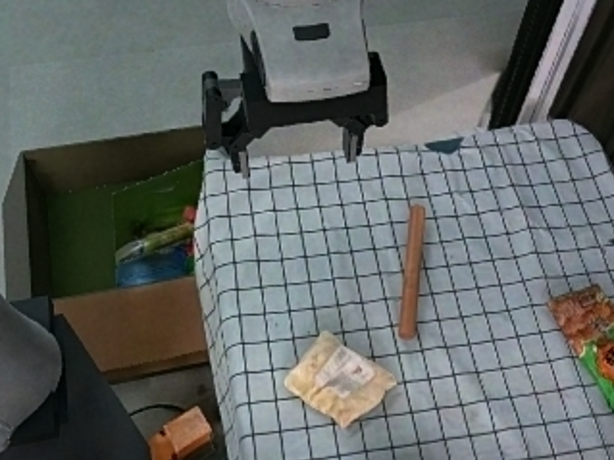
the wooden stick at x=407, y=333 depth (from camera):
1.03 m.
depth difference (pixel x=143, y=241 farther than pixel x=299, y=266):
0.44 m.
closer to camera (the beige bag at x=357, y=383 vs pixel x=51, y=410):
Pixel x=51, y=410.
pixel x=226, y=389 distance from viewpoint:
1.07 m.
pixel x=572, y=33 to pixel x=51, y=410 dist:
1.03 m.
